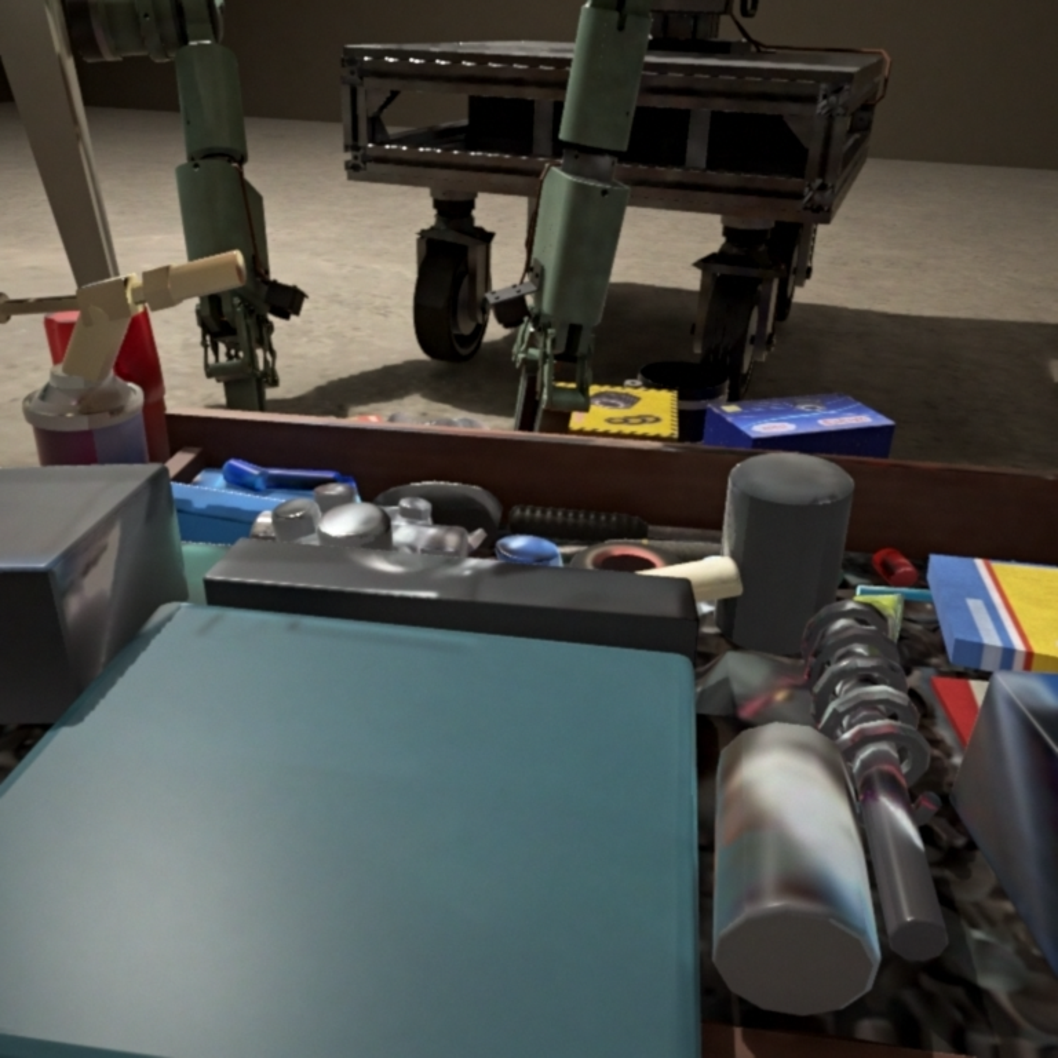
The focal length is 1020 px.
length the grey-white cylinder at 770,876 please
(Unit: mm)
95mm
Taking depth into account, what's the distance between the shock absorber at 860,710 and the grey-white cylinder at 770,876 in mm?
124mm
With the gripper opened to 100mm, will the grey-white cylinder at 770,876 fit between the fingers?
yes
